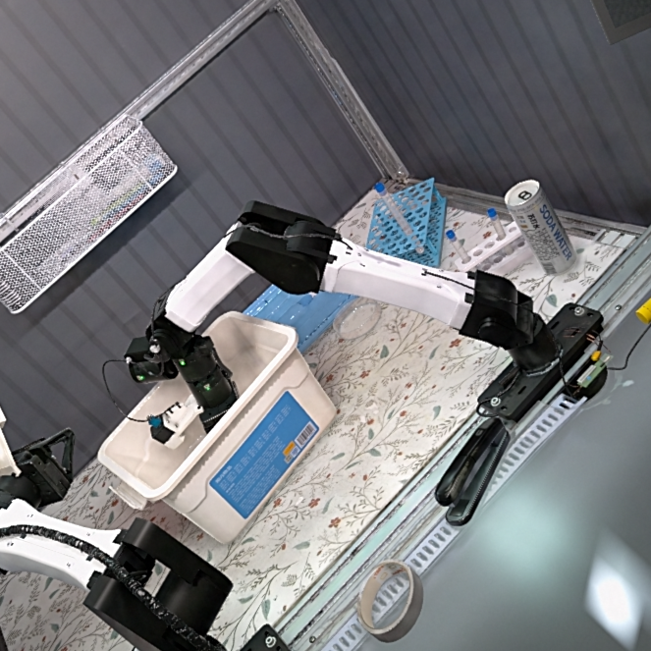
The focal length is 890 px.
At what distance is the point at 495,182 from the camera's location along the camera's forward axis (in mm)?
1665

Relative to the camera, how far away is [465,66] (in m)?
1.428

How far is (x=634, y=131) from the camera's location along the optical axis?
4.048 feet

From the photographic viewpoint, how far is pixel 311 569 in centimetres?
121.0

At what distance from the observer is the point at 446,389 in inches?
51.94

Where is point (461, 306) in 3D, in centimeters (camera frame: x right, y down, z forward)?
(17.6, -2.4, 114.5)

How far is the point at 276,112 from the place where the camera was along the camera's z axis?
5.906 feet

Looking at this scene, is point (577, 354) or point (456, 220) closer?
point (577, 354)

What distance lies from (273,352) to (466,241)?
406 mm

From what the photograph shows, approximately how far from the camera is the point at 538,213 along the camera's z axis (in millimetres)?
1286

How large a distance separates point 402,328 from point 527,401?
349 mm

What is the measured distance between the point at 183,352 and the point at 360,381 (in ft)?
1.030

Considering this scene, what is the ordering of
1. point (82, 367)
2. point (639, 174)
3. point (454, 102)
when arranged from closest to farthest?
point (639, 174) < point (454, 102) < point (82, 367)

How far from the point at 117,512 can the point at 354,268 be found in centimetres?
72.2

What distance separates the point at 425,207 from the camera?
1.608m

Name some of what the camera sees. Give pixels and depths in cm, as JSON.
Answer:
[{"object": "white mesh basket", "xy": [68, 245], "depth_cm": 153.3}, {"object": "black stapler", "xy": [455, 492], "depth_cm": 109.3}, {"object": "blue test tube rack", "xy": [425, 208], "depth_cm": 160.5}, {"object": "drink can", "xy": [529, 205], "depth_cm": 127.8}]

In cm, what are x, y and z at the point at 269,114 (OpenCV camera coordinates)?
(-11.3, -42.7, 179.4)

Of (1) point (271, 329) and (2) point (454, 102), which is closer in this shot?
(1) point (271, 329)
